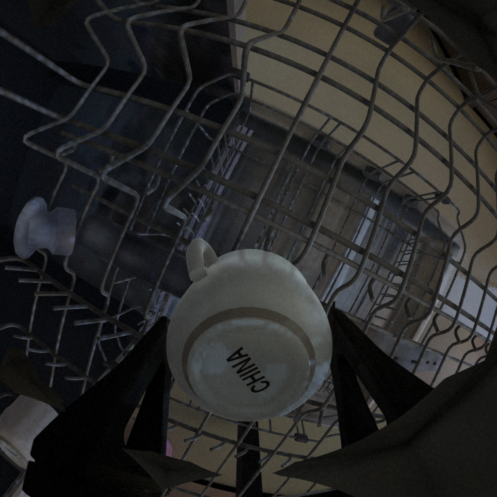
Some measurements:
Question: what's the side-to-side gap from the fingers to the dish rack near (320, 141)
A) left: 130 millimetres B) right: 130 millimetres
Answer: B

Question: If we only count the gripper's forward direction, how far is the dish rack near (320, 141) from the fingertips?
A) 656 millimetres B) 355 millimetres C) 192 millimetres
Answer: B

